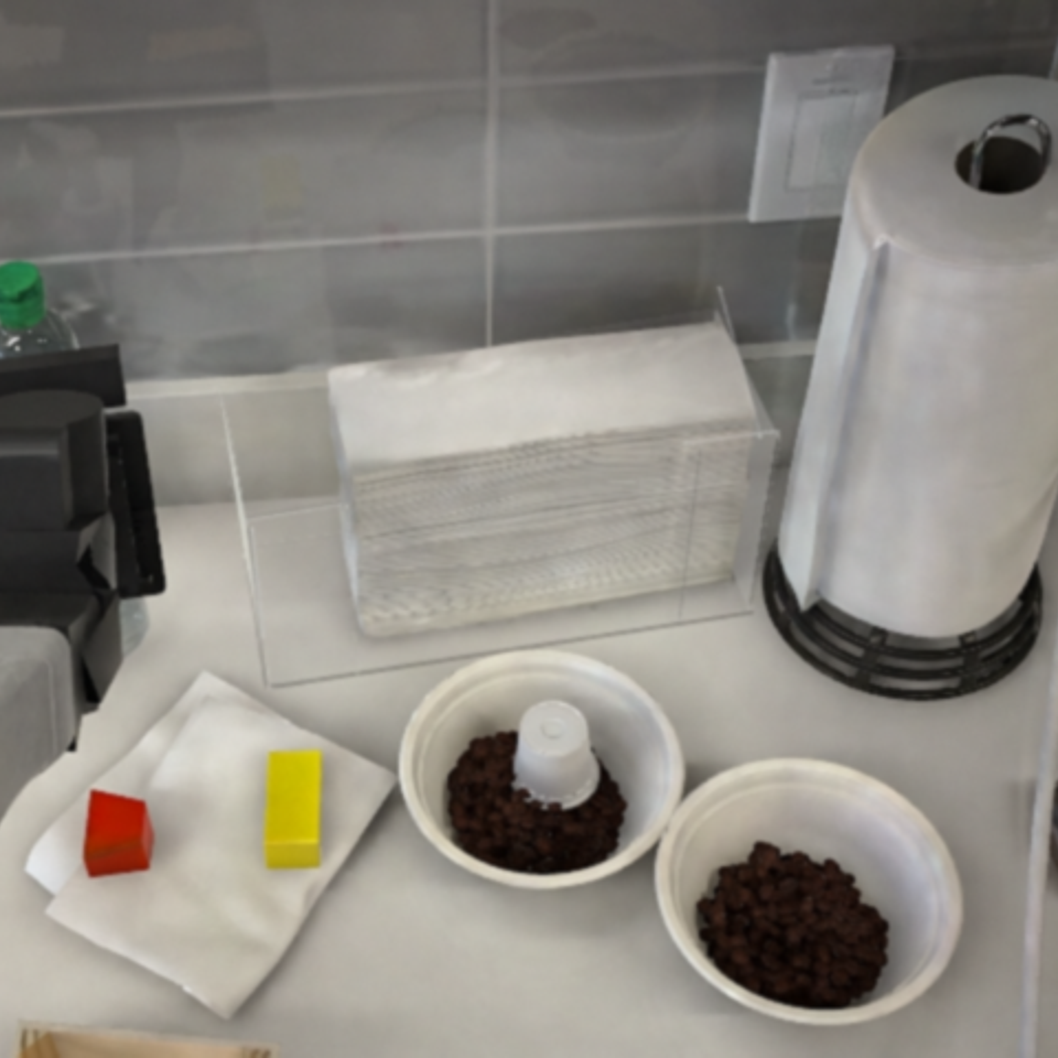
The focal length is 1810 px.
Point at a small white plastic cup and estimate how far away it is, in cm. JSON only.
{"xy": [563, 732], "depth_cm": 98.6}
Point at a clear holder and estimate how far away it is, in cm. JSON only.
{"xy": [305, 490], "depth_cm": 113.1}
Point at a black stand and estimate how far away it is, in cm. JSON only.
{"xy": [776, 571], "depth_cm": 111.4}
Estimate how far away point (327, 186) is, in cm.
102.6
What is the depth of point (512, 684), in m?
1.041
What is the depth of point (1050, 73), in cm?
99.1
